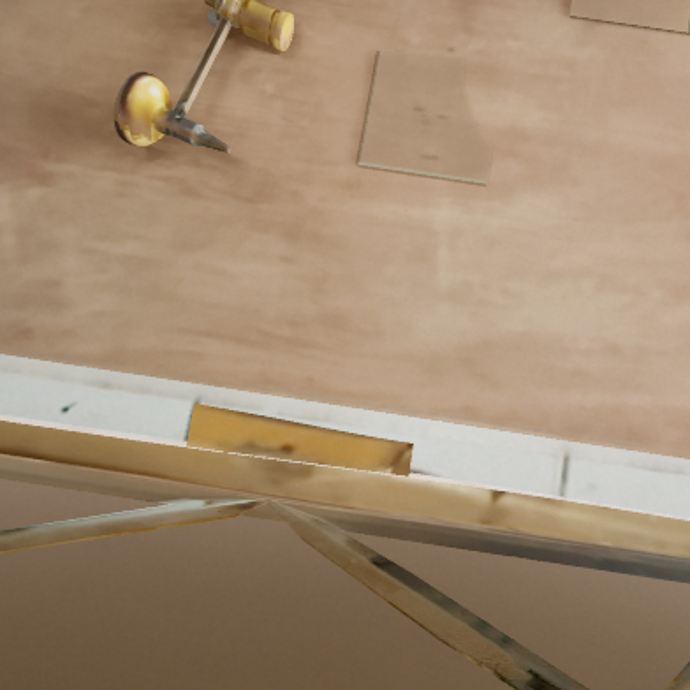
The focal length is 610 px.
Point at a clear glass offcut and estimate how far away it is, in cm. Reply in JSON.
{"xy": [412, 118], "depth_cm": 50.7}
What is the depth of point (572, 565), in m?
0.33
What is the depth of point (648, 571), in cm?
33.3
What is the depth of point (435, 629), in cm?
24.5
